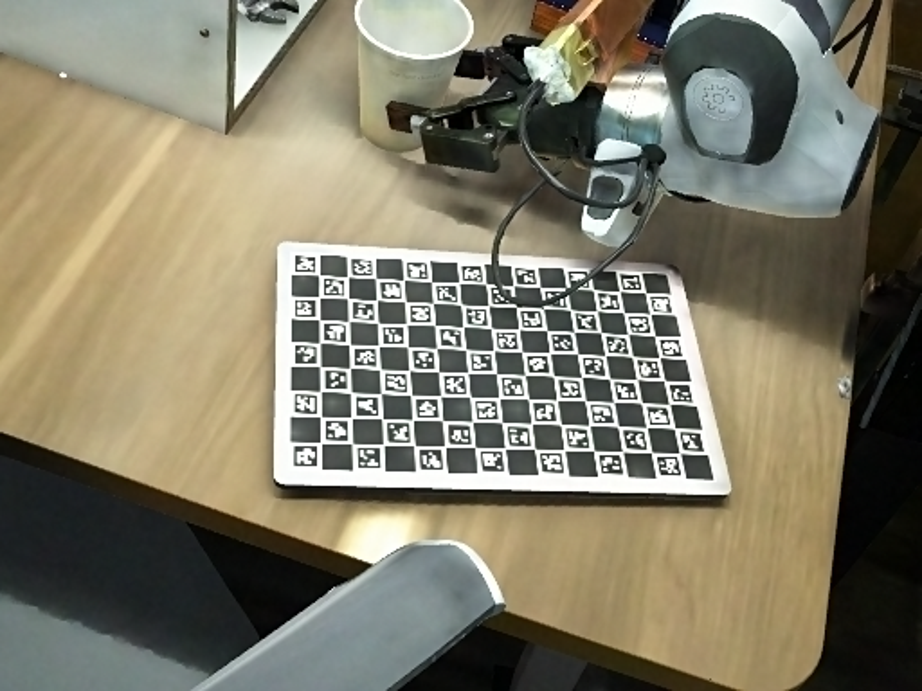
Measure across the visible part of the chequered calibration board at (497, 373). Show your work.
Actual size: about 29.8 cm
Edges: (275, 364), (705, 383)
Apparent size = sqrt((705 - 275)^2 + (383 - 364)^2) = 430 px
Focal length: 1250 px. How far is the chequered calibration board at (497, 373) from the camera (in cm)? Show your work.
Distance from the camera = focal length * actual size / apparent size = 1250 * 29.8 / 430 = 86.6 cm
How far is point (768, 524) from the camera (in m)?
0.83
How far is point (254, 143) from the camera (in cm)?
98.0
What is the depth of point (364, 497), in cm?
79.7
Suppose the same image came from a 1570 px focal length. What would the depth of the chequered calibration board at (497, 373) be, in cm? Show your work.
Distance from the camera = focal length * actual size / apparent size = 1570 * 29.8 / 430 = 108.8 cm
